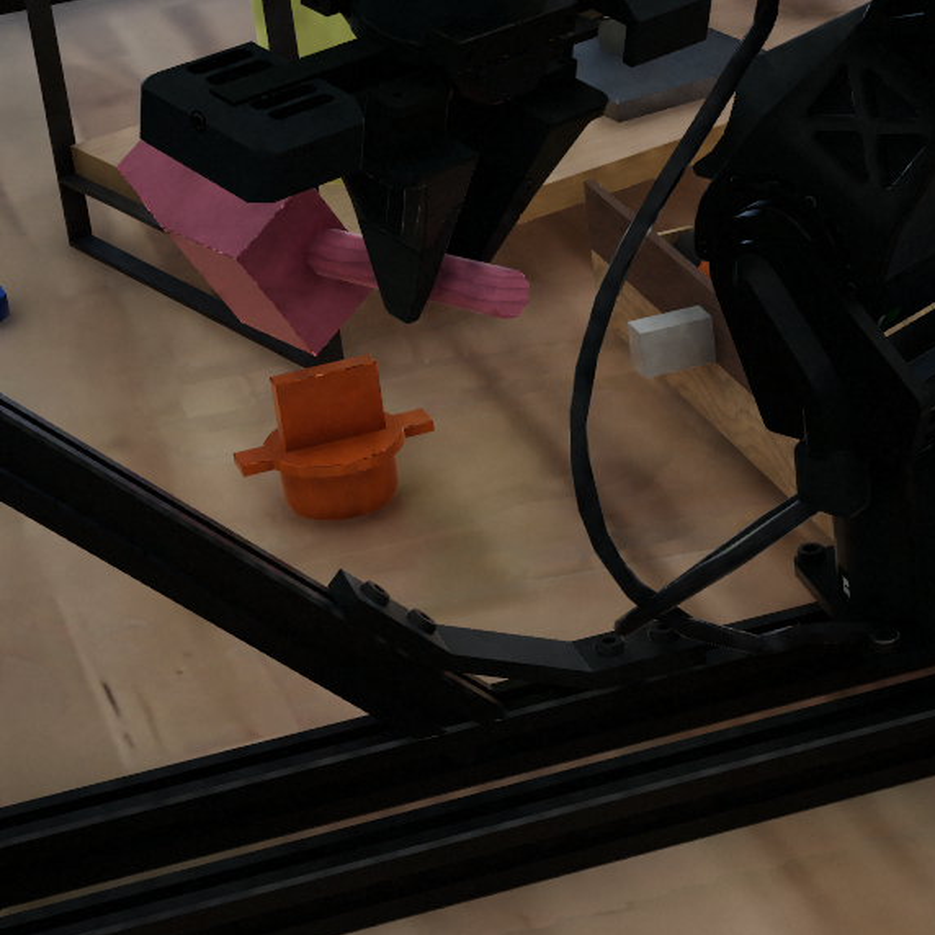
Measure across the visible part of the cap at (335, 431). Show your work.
True size: about 5.5 cm
Edges: (289, 507), (377, 363)
Size in pixels = sqrt((377 - 289)^2 + (507 - 363)^2) = 169 px
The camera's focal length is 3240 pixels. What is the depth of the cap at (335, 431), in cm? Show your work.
Distance from the camera = focal length * true size / size in pixels = 3240 * 5.5 / 169 = 105.4 cm
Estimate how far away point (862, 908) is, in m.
0.805
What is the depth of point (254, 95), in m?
0.877
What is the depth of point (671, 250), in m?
1.079
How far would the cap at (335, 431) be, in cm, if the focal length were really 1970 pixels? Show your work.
Distance from the camera = focal length * true size / size in pixels = 1970 * 5.5 / 169 = 64.1 cm
